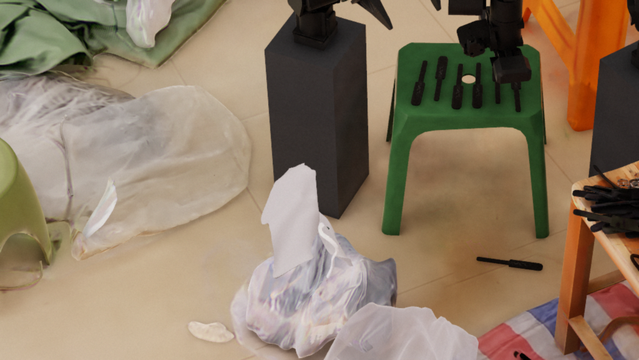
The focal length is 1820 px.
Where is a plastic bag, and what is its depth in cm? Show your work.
Location: (335, 275)
Opposite edges: (246, 324), (344, 236)
Span in the image = sqrt((344 - 246)^2 + (324 - 236)^2) = 132 px
Physical span ≈ 24.6 cm
Depth = focal length * physical span / span in the image = 1820 * 24.6 / 132 = 339.2 cm
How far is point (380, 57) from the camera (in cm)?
390.5
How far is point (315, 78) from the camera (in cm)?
332.5
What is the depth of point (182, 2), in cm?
398.5
